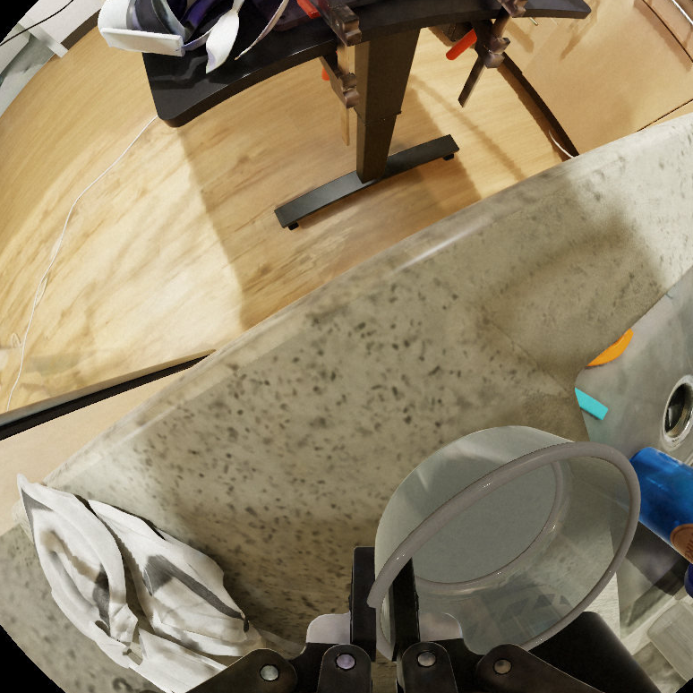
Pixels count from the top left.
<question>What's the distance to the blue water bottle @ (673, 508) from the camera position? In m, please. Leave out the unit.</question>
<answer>0.185</answer>
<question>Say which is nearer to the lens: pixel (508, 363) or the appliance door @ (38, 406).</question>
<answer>pixel (508, 363)</answer>
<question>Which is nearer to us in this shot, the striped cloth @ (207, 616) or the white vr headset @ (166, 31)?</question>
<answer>striped cloth</answer>
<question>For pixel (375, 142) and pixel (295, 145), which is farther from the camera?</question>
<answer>pixel (295, 145)</answer>
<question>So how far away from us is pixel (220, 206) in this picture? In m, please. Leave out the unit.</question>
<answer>0.976</answer>
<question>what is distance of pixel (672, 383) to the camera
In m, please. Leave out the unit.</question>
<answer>0.276</answer>
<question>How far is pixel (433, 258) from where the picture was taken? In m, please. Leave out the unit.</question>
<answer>0.124</answer>
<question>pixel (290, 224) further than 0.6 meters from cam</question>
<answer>Yes.</answer>
